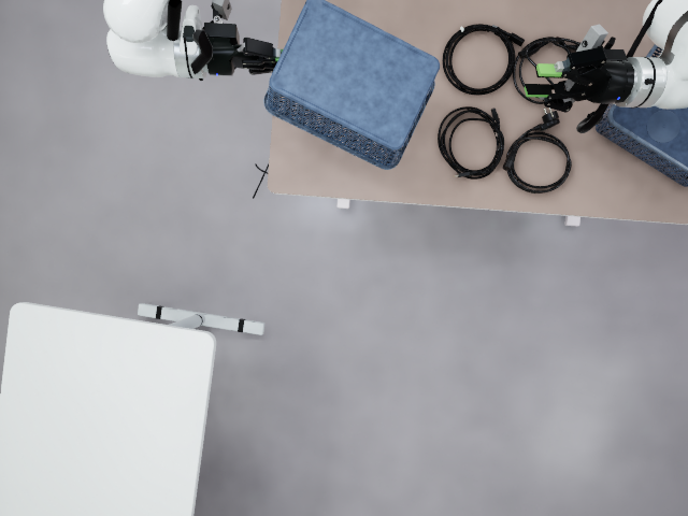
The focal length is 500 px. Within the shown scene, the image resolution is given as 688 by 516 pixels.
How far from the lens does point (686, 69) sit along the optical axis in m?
0.865

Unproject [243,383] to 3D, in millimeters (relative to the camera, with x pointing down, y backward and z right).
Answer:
(566, -2250, -454)

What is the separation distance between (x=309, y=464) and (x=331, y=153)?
60.52 inches

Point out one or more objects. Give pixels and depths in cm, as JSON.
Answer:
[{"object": "blue plastic basket", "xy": [330, 47], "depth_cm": 90.6}, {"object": "black coiled cable", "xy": [501, 142], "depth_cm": 121.7}]

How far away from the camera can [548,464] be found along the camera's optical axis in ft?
7.029

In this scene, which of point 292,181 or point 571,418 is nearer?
point 292,181

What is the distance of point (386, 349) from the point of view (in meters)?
2.189

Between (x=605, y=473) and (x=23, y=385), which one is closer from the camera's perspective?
(x=23, y=385)

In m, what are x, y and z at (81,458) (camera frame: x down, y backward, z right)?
(0.603, -1.497, -0.790)

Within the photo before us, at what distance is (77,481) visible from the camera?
4.922ft

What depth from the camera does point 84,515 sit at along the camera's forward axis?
59.12 inches

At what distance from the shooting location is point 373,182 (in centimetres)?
127.3

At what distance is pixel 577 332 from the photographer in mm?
2116

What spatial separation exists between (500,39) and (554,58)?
0.140 m

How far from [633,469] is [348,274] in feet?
4.801

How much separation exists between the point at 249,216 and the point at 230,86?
23.00 inches

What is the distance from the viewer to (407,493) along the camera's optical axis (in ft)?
7.216

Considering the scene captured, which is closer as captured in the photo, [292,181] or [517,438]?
[292,181]
